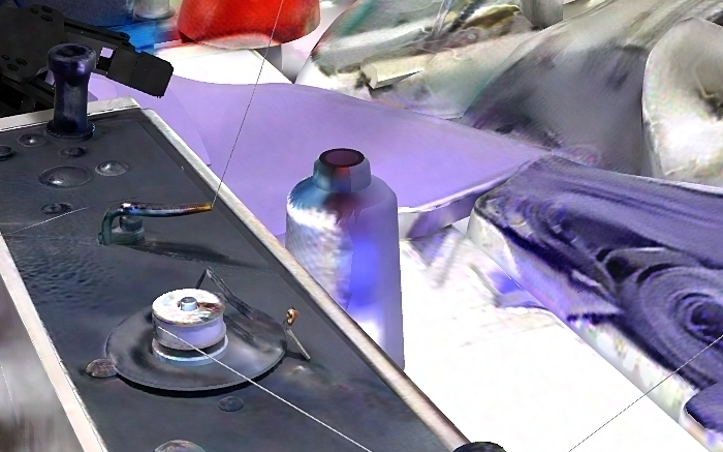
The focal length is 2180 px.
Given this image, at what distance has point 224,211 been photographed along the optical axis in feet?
2.496

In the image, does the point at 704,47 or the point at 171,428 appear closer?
the point at 171,428

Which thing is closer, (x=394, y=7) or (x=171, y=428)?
(x=171, y=428)

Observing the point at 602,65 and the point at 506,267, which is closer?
the point at 506,267

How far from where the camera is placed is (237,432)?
24.86 inches

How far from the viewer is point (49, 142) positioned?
81.1cm

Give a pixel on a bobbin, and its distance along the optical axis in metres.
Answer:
(189, 328), 0.652 metres

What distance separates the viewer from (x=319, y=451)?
62.3cm

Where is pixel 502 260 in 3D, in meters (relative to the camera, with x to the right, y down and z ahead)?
(0.079, 0.019, 1.222)

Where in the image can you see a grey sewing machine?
[65, 291]

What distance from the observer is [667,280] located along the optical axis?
1.157 meters

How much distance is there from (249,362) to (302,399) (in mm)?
23

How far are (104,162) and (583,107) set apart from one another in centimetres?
66.6

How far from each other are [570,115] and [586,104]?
0.040ft

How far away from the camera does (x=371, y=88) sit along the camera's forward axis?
4.908 ft

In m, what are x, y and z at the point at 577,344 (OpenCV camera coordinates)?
(0.111, 0.061, 1.122)

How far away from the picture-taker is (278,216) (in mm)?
1215

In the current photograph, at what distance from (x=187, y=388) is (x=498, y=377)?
0.463 metres

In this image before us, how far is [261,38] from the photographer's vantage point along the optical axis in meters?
1.478
